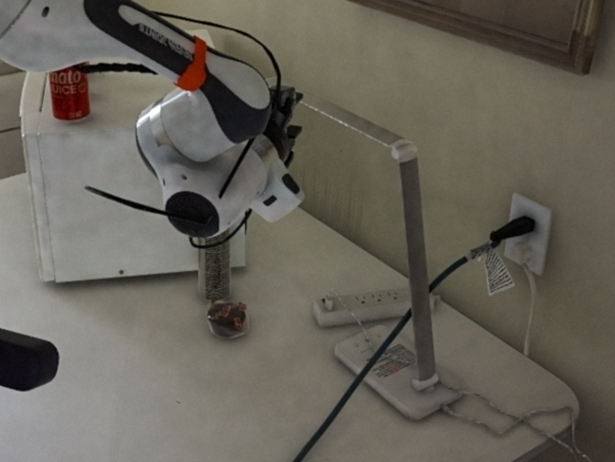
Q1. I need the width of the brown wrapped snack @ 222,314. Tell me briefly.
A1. roughly 7 cm

